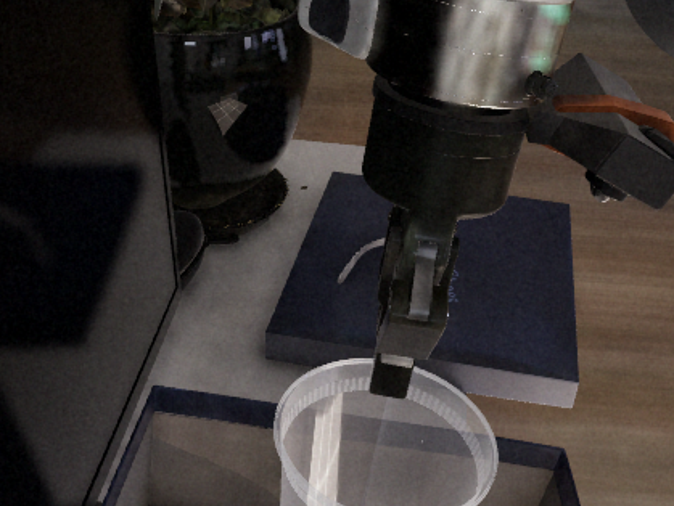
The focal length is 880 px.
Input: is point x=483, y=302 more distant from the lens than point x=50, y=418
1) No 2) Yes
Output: 2) Yes
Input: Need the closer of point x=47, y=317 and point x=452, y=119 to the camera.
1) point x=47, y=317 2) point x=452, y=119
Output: 2) point x=452, y=119
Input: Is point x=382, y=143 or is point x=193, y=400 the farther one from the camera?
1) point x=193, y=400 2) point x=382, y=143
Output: 1) point x=193, y=400
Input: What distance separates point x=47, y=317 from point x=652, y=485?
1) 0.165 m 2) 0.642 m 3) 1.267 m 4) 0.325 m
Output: 3) 1.267 m
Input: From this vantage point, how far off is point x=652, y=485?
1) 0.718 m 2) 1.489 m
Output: 2) 1.489 m
